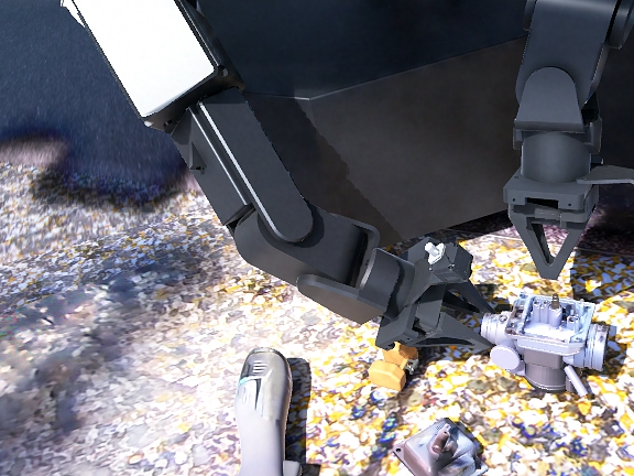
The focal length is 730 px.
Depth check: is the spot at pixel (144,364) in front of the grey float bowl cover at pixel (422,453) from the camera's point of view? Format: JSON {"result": false}
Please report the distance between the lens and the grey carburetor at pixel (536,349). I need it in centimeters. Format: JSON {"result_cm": 66.6}
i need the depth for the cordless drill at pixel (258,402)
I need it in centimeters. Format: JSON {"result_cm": 69.0}
